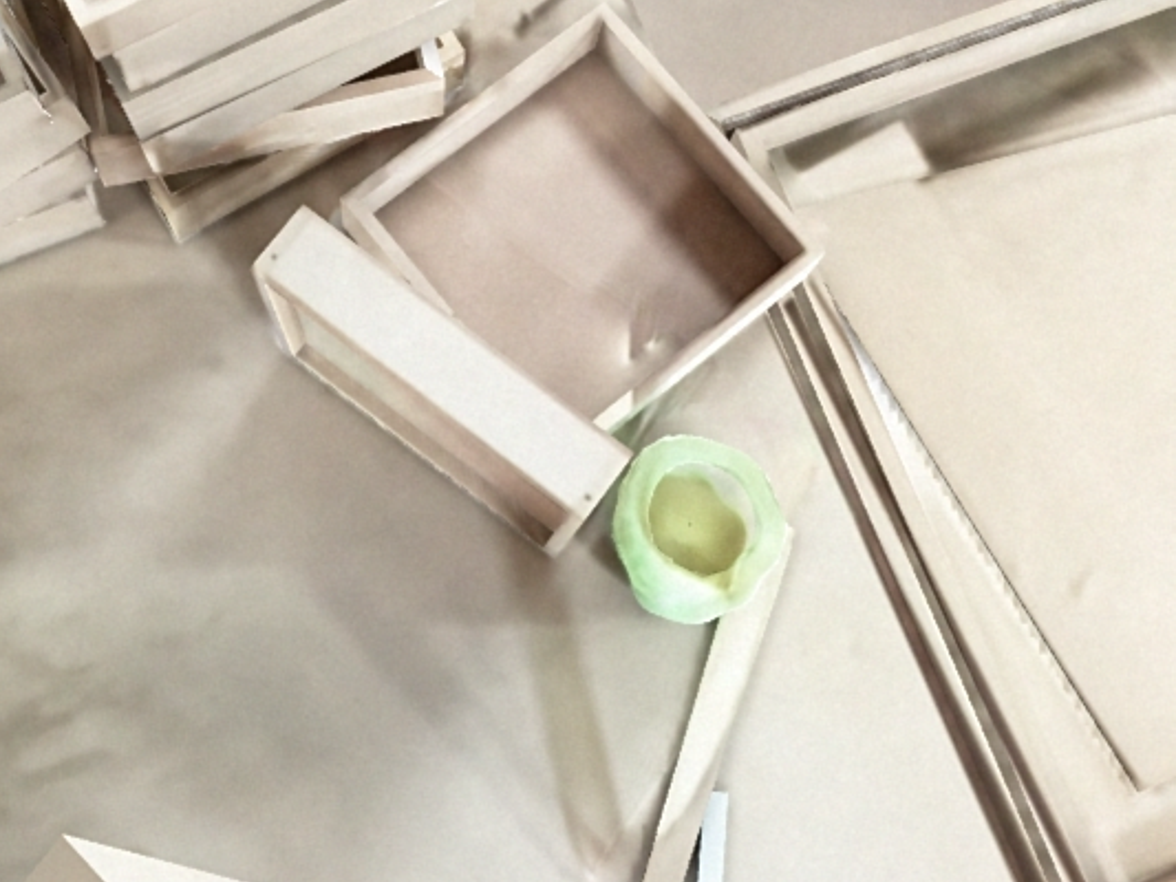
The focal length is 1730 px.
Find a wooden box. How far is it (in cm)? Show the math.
Location: (382, 334)
Endpoints: (260, 254), (595, 506)
Span in pixels = √((595 - 260)² + (506 - 254)²) = 419 px
Real span ≈ 20.1 cm
Distance = focal length · real span / span in pixels = 1730 · 20.1 / 419 = 83.0 cm
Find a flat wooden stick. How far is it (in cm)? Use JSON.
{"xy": [687, 797], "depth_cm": 96.6}
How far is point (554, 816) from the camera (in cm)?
97.0
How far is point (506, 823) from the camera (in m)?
0.97
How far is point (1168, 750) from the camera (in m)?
1.01
